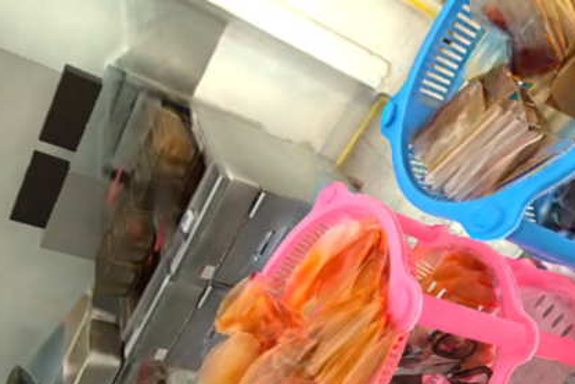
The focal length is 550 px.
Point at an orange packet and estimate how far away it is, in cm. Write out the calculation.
Position in the image: (456, 273)
Edges: (458, 299), (482, 262)
Size in pixels = sqrt((482 - 458)**2 + (299 - 262)**2) = 44 px
True size ~ 4.4 cm
Distance = focal length * true size / size in pixels = 550 * 4.4 / 44 = 55.0 cm
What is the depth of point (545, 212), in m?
0.514
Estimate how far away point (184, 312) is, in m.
1.934
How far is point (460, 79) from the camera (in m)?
0.461
